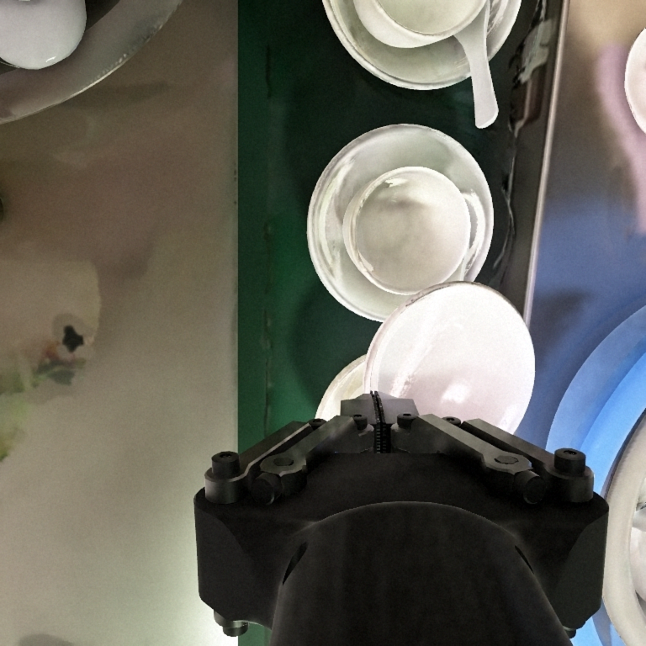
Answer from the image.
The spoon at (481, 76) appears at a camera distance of 28.6cm.
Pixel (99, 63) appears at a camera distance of 18.5cm.
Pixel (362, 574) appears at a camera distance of 7.6cm.
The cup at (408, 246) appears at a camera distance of 34.8cm.
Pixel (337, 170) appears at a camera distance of 31.2cm.
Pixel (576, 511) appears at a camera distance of 11.3cm.
